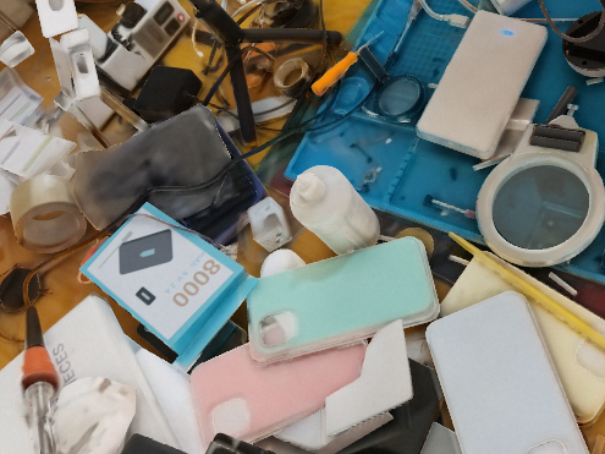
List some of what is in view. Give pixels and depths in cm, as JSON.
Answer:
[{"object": "mint green phone case", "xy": [341, 288], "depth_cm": 69.3}, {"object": "white magnifier", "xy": [539, 212], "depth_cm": 64.5}, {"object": "white power bank", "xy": [457, 115], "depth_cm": 70.7}, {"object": "yellow pencil", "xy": [498, 267], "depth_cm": 64.2}, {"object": "light blue phone case", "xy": [507, 427], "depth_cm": 57.8}]

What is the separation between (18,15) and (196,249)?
624mm

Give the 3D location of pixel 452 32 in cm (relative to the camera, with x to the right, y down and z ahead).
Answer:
(16.1, -20.8, 79.2)

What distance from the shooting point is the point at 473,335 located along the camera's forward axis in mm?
620

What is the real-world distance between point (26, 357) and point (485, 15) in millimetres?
557

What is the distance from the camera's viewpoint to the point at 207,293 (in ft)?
2.412

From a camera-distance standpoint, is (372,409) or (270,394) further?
(270,394)

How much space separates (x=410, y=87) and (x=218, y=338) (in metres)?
0.321

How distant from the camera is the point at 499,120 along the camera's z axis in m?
0.693

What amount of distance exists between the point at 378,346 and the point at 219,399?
155 mm

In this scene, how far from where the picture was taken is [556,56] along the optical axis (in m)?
0.720

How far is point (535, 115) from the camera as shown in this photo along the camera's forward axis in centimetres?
70.4

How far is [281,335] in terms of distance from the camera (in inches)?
27.02

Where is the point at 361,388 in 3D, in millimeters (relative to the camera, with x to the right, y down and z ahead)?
(49, 133, 625)

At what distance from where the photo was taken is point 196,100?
91.2 cm

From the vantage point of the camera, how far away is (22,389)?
0.707 metres

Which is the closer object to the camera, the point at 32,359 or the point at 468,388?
the point at 468,388

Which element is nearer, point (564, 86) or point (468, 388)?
point (468, 388)
